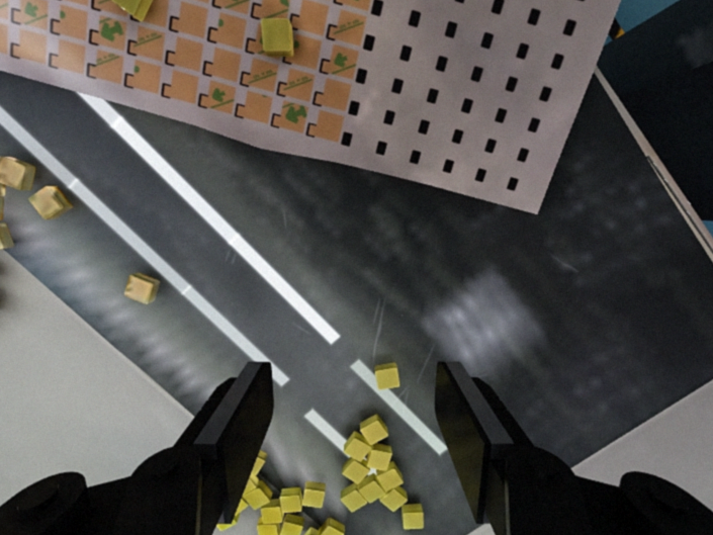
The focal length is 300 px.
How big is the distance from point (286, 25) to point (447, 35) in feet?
0.20

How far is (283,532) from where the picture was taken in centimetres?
16.4

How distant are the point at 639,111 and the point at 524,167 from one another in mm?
194

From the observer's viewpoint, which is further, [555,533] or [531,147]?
[531,147]

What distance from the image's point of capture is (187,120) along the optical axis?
0.12 meters

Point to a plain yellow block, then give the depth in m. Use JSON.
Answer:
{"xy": [390, 380], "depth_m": 0.144}

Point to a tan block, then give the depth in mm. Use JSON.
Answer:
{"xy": [1, 238], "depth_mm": 128}

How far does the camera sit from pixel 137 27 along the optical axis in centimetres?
11.2

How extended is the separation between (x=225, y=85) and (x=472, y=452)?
0.483 ft

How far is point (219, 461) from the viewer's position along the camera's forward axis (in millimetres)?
68

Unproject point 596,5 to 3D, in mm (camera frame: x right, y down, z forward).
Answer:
(90, -99, 112)

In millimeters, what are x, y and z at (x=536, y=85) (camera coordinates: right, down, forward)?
(71, -72, 118)

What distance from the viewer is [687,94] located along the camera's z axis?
7.64 inches

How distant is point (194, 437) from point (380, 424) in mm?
98

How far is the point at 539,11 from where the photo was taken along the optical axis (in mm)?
112

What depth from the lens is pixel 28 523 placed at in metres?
0.05

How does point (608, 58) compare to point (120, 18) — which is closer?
point (120, 18)

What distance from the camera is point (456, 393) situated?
0.09 metres

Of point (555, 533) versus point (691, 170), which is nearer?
point (555, 533)
